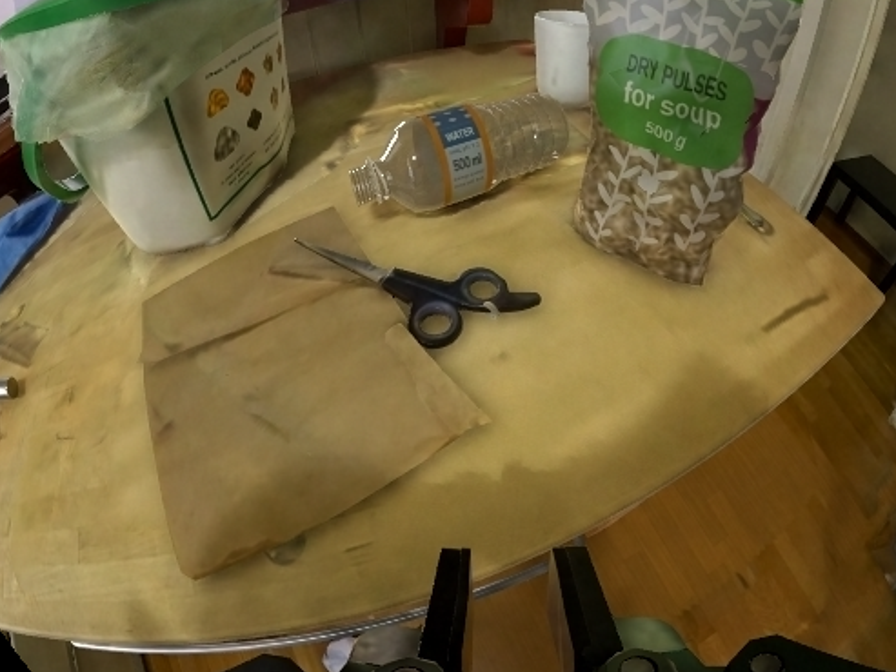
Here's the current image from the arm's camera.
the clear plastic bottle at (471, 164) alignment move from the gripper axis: Left: 2.0 centimeters, up: 15.3 centimeters.
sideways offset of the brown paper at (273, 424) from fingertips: Left: 11.5 centimeters.
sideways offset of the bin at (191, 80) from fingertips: Left: 19.7 centimeters.
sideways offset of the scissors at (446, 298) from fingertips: Left: 3.2 centimeters.
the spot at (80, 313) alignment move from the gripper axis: Left: 35.4 centimeters, up: 5.1 centimeters.
